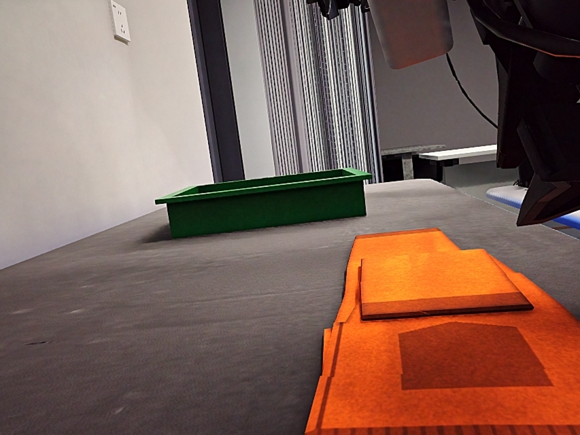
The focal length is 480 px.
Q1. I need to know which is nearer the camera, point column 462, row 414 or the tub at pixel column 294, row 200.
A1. point column 462, row 414

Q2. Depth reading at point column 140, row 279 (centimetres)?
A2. 55.8

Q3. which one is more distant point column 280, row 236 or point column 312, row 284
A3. point column 280, row 236

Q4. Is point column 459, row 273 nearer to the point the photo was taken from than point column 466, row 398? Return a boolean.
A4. False

